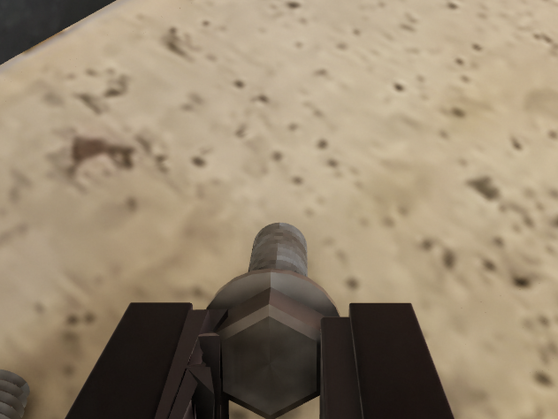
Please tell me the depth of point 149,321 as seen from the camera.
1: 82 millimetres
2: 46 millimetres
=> 1
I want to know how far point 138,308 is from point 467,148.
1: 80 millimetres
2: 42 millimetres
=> 1
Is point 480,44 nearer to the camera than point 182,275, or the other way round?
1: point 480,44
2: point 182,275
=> 2
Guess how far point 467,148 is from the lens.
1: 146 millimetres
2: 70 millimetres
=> 1
